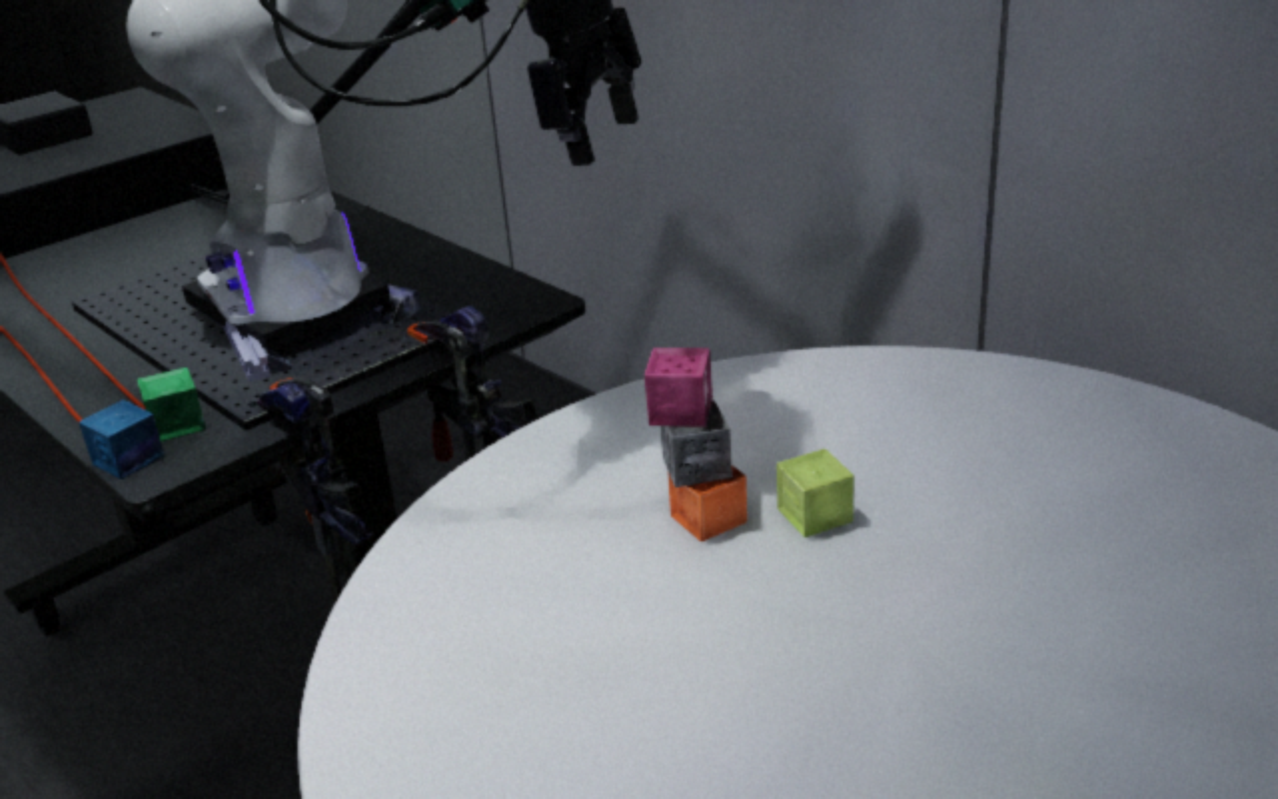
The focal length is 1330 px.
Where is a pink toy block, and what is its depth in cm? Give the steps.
Pixel: (679, 392)
Opposite edges: (678, 347), (678, 426)
Size in pixels = 426 - 347 = 79 px
Physical size ≈ 7.5 cm
Distance from the camera = focal length * physical size / size in pixels = 1330 * 7.5 / 79 = 126.3 cm
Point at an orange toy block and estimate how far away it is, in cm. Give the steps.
Pixel: (717, 516)
Opposite edges: (671, 507), (746, 500)
Size in pixels = sqrt((746 - 671)^2 + (507 - 500)^2) = 75 px
Physical size ≈ 7.4 cm
Distance from the camera = focal length * physical size / size in pixels = 1330 * 7.4 / 75 = 131.2 cm
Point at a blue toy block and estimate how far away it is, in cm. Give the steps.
Pixel: (120, 446)
Opposite edges: (90, 455), (155, 423)
Size in pixels = sqrt((155 - 90)^2 + (455 - 423)^2) = 72 px
Physical size ≈ 7.9 cm
Distance from the camera = focal length * physical size / size in pixels = 1330 * 7.9 / 72 = 145.9 cm
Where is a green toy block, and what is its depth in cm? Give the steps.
Pixel: (811, 494)
Opposite edges: (804, 455), (827, 529)
Size in pixels = sqrt((827 - 804)^2 + (529 - 455)^2) = 77 px
Physical size ≈ 7.2 cm
Distance from the camera = focal length * physical size / size in pixels = 1330 * 7.2 / 77 = 124.4 cm
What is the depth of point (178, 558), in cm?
254.2
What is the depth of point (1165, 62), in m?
1.697
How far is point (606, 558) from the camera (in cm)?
122.3
